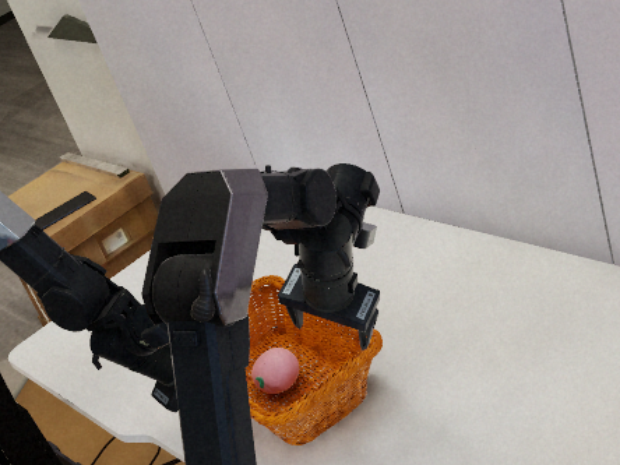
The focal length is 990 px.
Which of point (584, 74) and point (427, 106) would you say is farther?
point (427, 106)

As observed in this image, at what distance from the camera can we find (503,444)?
45.37 inches

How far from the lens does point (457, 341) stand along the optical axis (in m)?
1.336

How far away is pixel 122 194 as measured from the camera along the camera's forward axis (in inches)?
98.43

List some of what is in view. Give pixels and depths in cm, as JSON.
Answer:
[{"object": "pink peach", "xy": [281, 363], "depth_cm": 130.7}, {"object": "flat black strip", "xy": [56, 214], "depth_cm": 246.6}, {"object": "brown box", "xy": [78, 178], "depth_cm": 264.3}, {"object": "light grey strip", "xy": [123, 171], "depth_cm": 255.1}]

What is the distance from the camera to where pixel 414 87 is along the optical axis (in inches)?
57.52

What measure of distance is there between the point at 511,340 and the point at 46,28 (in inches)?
65.54

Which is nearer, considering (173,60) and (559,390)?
(559,390)

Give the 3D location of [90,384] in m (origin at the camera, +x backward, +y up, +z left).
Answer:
(-1.523, -0.236, 0.341)

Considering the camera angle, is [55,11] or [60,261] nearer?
[60,261]

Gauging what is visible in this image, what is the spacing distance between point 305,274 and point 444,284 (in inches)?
17.47

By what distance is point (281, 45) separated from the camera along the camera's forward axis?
1652 millimetres

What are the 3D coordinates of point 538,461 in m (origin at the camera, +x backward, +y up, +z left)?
(-1.115, -0.257, -0.256)

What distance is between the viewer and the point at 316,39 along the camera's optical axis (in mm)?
1570

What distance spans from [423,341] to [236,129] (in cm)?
73.1

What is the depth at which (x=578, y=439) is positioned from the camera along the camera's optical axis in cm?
112.4

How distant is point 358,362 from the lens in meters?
1.222

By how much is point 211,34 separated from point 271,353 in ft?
2.368
